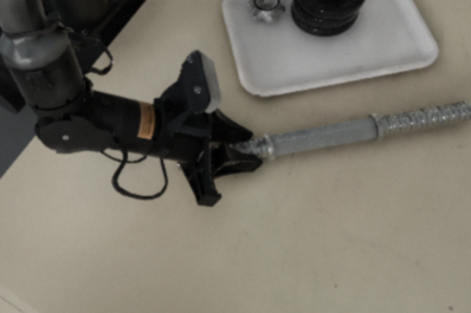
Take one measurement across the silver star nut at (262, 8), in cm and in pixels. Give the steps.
Physical span: about 4.4 cm
Opposite edges: (251, 13), (280, 2)
Span in the image = sqrt((280 - 251)^2 + (13 - 2)^2) = 31 px
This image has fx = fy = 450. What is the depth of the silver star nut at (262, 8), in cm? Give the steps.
Distance = focal length * physical span / span in the image = 450 * 4.4 / 31 = 63.9 cm
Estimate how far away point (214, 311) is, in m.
0.486
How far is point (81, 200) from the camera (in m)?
0.565
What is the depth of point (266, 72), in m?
0.620
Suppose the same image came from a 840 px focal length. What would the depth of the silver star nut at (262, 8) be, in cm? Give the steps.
Distance = focal length * physical span / span in the image = 840 * 4.4 / 31 = 119.2 cm
